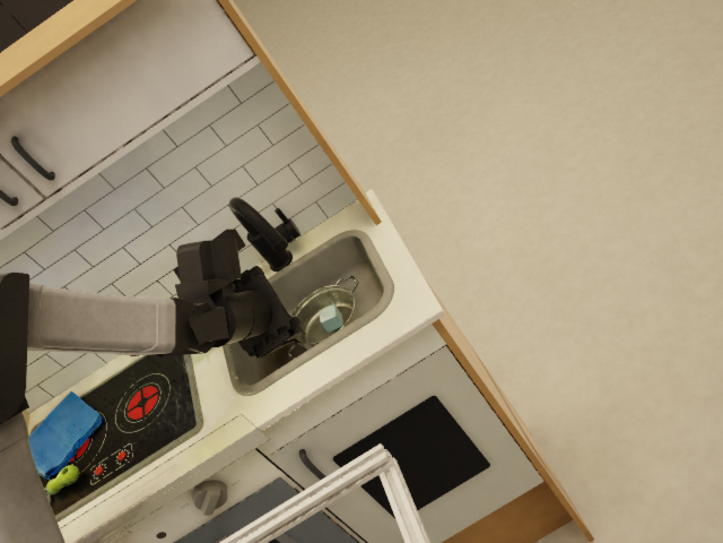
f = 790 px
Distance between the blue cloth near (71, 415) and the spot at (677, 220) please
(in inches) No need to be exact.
Measured in 3D, the distance from the blue cloth near (71, 415) to the spot at (677, 220) is 50 inches.

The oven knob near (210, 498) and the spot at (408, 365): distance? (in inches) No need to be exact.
Going straight from the oven knob near (210, 498) to the spot at (408, 365) covers 12 inches.

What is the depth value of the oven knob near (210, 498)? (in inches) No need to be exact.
Measured from the camera, the oven knob near (210, 498) is 38 inches away.

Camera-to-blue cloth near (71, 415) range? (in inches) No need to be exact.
The distance from the camera to the blue cloth near (71, 415) is 44 inches.

